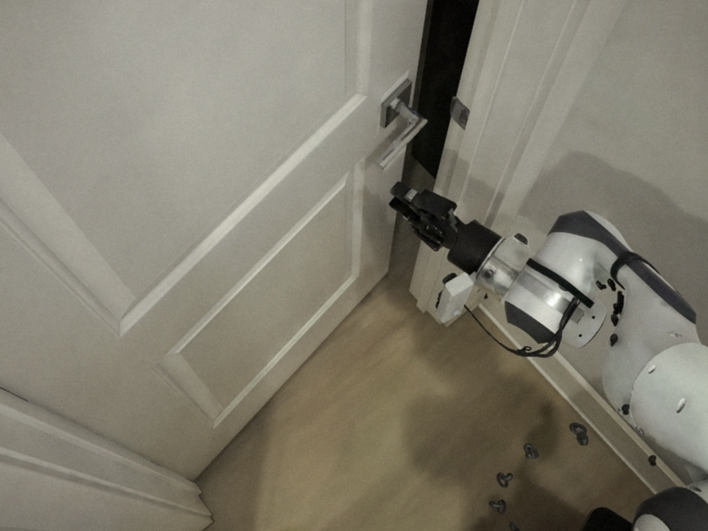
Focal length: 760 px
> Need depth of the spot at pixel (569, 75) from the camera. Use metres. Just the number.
1.020
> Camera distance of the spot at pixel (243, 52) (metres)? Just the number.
0.796
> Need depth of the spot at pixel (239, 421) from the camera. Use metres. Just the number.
1.878
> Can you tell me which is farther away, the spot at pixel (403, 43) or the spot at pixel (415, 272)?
spot at pixel (415, 272)
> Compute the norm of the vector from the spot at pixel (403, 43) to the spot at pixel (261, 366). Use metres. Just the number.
0.860
